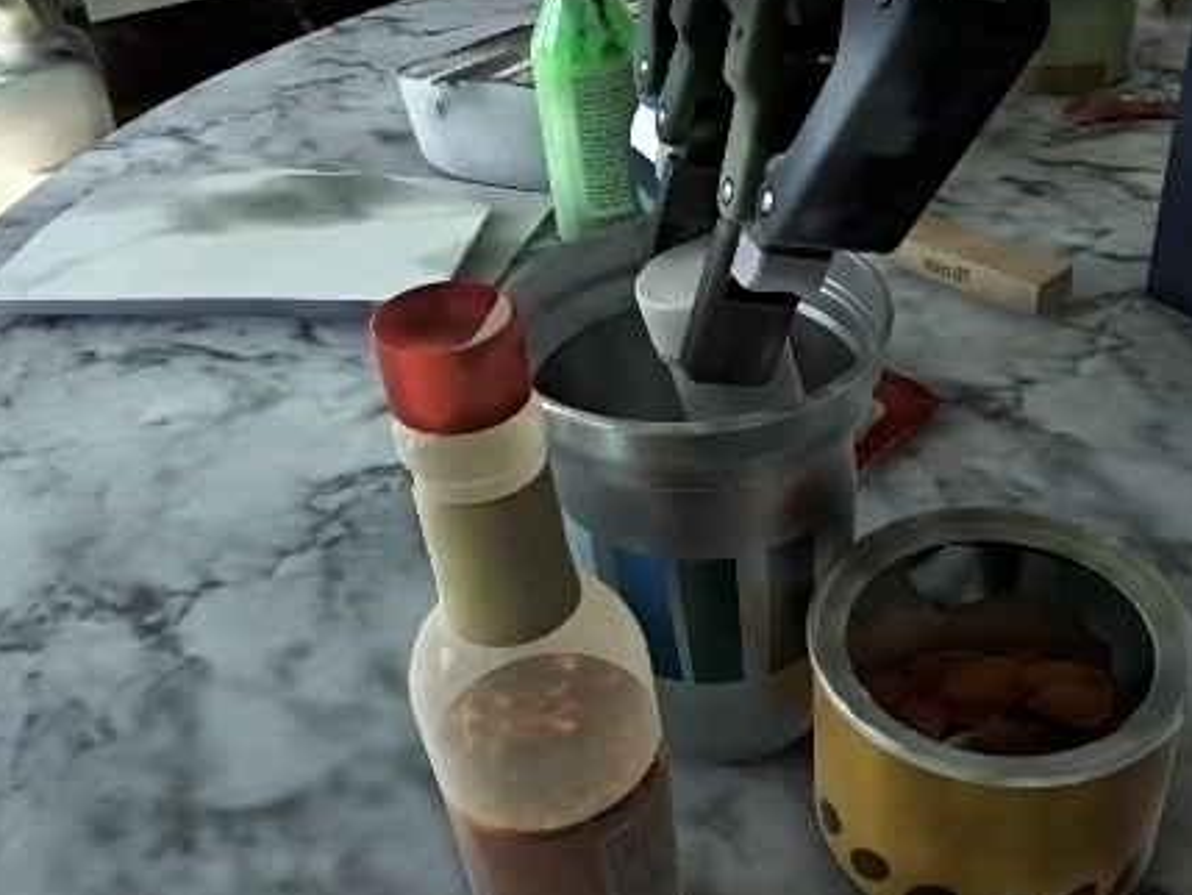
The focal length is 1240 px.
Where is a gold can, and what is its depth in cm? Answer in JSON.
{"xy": [993, 721], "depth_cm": 31.5}
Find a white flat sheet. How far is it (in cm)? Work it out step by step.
Pixel: (276, 220)
Opposite edges: (33, 237), (521, 245)
Apparent span = √((521 − 33)² + (245 − 237)²) = 488 px
True span ≈ 25.2 cm
Distance = focal length × true span / apparent span = 1240 × 25.2 / 488 = 64.0 cm
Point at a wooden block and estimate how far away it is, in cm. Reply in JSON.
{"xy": [926, 245], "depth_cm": 52.4}
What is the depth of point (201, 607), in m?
0.409
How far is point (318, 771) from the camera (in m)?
0.349
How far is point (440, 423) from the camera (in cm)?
18.5
